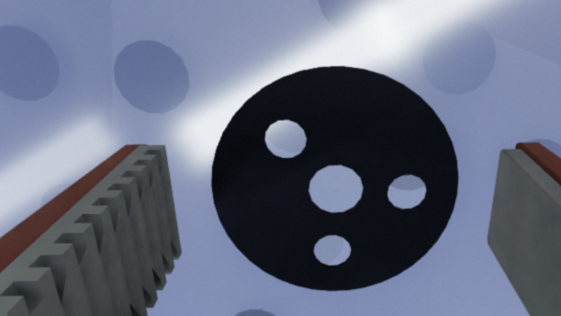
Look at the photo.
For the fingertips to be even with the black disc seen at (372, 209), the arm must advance 0.9 centimeters.
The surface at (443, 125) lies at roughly 8.2 centimeters from the camera.
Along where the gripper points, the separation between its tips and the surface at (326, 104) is 0.9 centimeters.
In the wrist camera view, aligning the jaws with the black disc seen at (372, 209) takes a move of 0.7 centimeters right and 0.7 centimeters down.
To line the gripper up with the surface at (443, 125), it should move 2.0 centimeters right and 1.0 centimeters up.
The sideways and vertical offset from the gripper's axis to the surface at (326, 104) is 0.1 centimeters left and 1.4 centimeters up.
